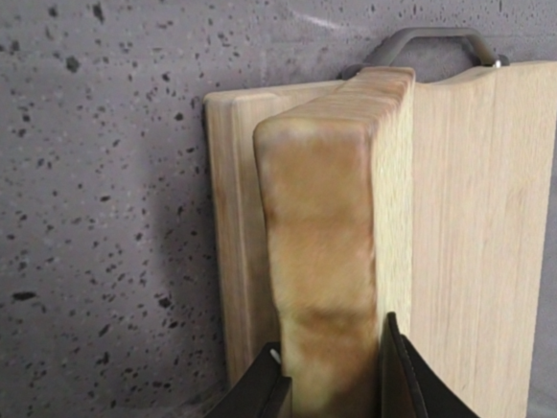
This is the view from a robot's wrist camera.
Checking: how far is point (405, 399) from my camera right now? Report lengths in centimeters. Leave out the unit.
8.4
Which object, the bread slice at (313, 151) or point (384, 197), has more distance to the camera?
point (384, 197)
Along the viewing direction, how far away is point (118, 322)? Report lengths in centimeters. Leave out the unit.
15.8
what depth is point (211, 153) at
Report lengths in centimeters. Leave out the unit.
16.2
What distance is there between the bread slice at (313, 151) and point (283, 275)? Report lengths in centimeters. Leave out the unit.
2.3
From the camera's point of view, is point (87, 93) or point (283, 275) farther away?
point (87, 93)
